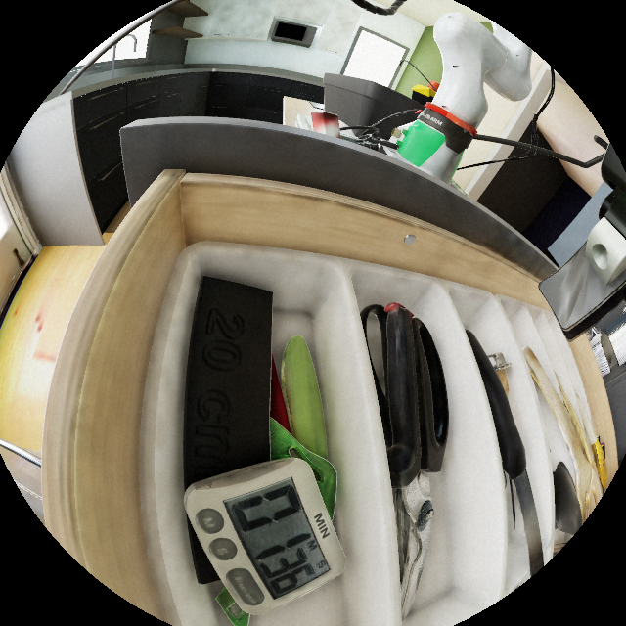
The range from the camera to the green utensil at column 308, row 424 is 12.6 centimetres.
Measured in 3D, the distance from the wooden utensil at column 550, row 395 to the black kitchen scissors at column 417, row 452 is 21.8 centimetres.
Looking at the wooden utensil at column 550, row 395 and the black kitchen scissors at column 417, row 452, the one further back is the wooden utensil.
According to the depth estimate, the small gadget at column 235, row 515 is 6.9 centimetres from the camera.
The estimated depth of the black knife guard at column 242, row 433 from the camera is 10.1 centimetres.
